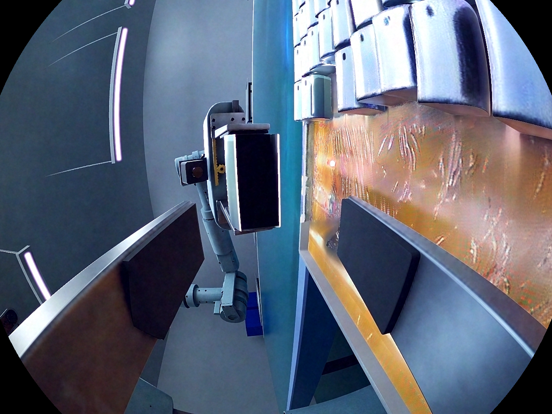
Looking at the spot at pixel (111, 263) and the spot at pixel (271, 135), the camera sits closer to the spot at pixel (111, 263).
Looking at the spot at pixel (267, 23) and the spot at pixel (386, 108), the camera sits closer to the spot at pixel (386, 108).
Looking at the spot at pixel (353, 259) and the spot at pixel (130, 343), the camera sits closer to the spot at pixel (130, 343).
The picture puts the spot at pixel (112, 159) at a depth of 125 cm.
